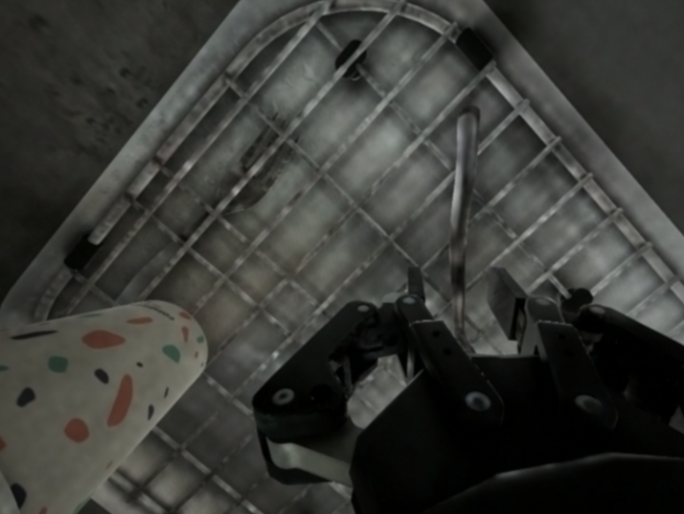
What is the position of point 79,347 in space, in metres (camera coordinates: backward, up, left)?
(-0.135, -0.036, 0.097)

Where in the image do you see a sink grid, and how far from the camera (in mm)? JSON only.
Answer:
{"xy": [471, 41], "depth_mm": 153}

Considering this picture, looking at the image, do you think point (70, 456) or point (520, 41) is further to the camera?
point (520, 41)

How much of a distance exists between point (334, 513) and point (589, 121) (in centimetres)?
28.8

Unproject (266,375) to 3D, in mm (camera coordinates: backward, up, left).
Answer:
(-226, -86, 49)

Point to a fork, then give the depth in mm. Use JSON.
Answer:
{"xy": [460, 228], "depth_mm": 151}

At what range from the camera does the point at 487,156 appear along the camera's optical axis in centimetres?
17.9

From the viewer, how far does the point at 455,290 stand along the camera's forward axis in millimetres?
156

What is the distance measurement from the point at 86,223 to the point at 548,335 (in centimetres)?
24.7

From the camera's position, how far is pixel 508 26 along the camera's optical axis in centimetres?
14.6

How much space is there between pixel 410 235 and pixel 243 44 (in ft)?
0.460

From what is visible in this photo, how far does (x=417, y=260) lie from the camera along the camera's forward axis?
19.7 cm

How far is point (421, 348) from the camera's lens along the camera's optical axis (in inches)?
3.46

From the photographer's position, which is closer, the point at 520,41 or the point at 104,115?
the point at 520,41

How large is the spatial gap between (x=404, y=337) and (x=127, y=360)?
4.66 inches

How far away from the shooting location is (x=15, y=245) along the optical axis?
198 mm

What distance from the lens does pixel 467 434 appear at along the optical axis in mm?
64

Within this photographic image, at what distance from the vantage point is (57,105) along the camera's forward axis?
158mm

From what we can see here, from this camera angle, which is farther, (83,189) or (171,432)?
(171,432)
